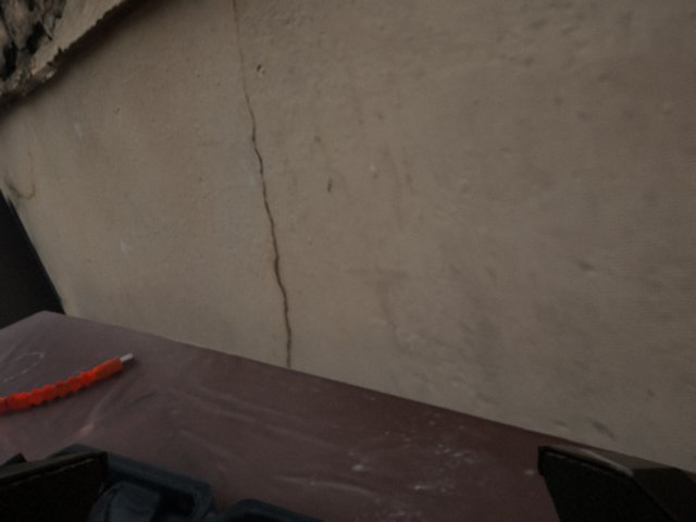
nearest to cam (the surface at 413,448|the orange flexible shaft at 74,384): surface at 413,448
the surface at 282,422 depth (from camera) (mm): 391
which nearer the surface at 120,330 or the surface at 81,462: surface at 81,462
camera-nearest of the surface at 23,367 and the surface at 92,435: surface at 92,435
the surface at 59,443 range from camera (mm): 463
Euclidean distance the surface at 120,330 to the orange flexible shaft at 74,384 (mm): 166
